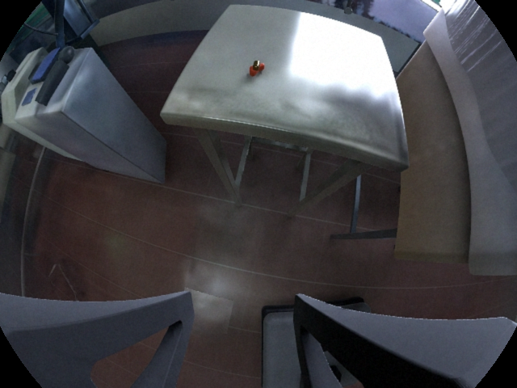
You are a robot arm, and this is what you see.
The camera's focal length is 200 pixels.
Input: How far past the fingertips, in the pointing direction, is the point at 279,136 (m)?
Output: About 0.137 metres.
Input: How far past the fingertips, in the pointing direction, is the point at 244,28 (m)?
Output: About 0.178 metres.
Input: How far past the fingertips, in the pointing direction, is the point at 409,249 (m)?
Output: About 0.195 metres.
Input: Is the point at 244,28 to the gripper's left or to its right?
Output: Left.
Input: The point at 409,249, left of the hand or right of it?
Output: Right.
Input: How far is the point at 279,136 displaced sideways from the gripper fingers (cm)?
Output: Right 2.9 centimetres.
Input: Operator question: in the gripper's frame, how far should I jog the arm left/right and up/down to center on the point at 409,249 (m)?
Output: Right 0.274 metres, down 0.056 metres.
